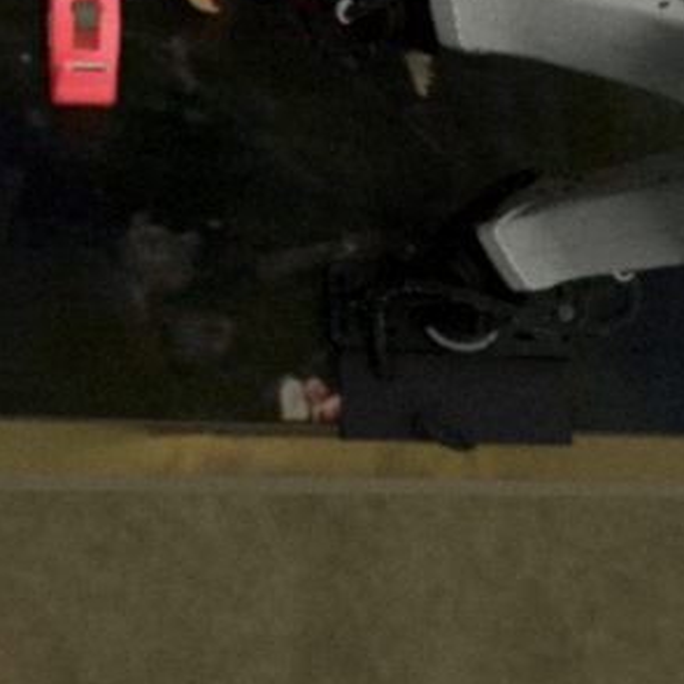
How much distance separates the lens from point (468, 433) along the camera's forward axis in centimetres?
85.0

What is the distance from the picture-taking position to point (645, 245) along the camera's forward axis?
2.053 feet

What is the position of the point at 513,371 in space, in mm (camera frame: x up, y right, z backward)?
(-20, 129, -875)

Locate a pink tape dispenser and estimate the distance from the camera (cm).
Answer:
(73, 75), 79.7 cm

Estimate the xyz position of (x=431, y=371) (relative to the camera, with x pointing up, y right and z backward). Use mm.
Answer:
(-21, 66, -854)

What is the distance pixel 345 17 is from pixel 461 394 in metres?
0.334

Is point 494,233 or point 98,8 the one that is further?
point 98,8

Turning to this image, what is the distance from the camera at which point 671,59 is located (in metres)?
0.526

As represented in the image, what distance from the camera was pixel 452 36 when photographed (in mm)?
615

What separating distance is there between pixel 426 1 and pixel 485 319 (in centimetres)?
25.4

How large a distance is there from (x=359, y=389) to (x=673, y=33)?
1.277ft

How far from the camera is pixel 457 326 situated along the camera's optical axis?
32.25 inches

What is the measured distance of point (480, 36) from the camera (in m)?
0.604

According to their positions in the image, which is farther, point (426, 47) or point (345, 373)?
point (345, 373)

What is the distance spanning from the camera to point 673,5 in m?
0.516

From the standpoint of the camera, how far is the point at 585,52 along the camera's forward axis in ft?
1.854

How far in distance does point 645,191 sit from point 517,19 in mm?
113

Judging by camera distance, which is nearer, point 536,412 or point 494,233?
point 494,233
